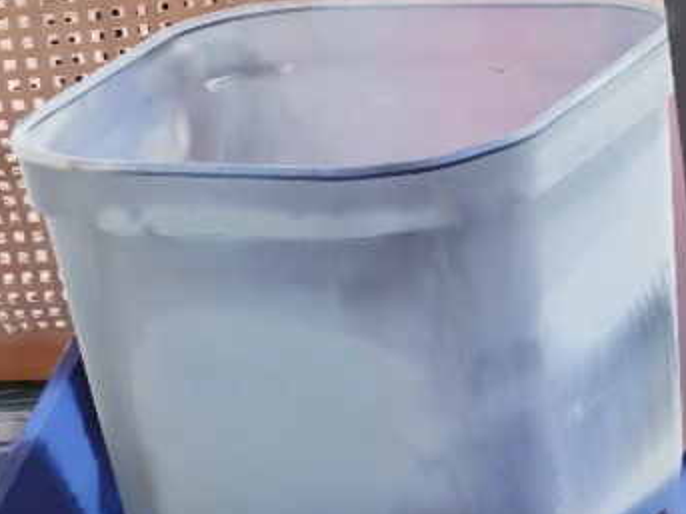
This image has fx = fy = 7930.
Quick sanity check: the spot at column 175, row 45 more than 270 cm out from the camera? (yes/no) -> no
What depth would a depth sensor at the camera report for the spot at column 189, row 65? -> Depth: 194 cm.
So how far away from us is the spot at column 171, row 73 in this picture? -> Roughly 194 cm from the viewpoint.
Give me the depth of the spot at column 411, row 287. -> 181 cm or so.
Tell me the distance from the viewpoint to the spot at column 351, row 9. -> Estimated at 194 cm.
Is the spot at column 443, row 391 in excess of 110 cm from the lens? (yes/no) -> yes
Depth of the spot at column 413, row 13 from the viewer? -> Somewhere near 194 cm.
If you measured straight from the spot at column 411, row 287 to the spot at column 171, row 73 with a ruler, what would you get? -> Roughly 15 cm.
